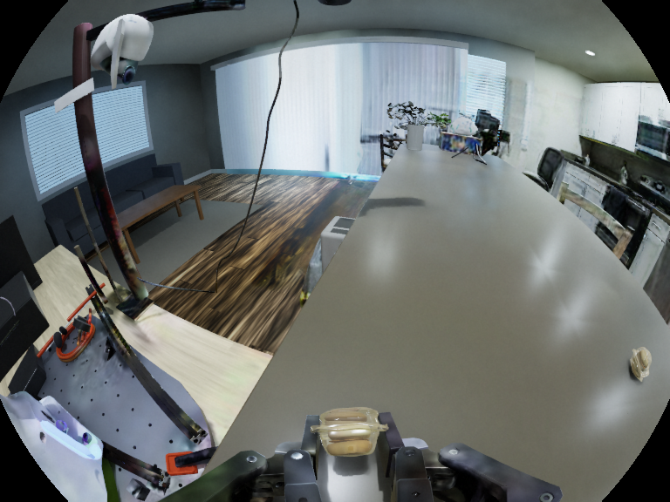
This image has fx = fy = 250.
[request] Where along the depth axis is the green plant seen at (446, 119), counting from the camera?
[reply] It's roughly 1088 mm from the lens.
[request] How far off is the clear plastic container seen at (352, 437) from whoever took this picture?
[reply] 98 mm or so.
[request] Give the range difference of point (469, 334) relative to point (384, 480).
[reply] Point (469, 334) is farther by 106 mm.
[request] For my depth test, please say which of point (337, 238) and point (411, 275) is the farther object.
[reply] Farther: point (337, 238)
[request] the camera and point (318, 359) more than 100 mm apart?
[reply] yes
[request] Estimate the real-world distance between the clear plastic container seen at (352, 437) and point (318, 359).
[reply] Estimated: 111 mm.
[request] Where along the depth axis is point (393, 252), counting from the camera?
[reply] It's about 353 mm away.
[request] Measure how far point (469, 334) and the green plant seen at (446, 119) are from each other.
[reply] I'd say 1231 mm.
